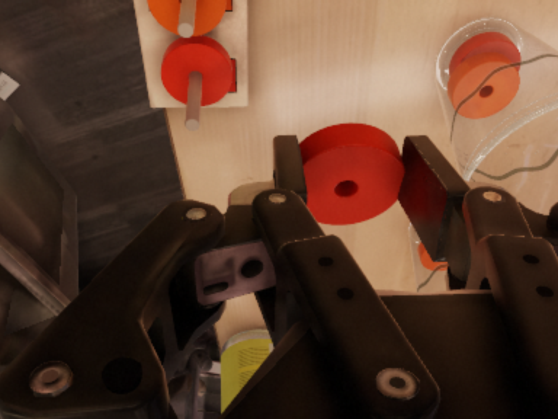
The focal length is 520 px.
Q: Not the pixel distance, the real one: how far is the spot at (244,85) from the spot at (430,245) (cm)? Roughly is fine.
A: About 18 cm.
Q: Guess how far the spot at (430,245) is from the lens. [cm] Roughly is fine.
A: About 14 cm.
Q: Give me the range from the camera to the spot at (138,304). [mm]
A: About 86 mm.
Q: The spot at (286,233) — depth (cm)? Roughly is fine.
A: About 10 cm.
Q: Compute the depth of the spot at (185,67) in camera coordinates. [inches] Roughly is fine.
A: About 10 in.
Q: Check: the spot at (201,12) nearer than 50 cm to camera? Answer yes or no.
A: Yes.
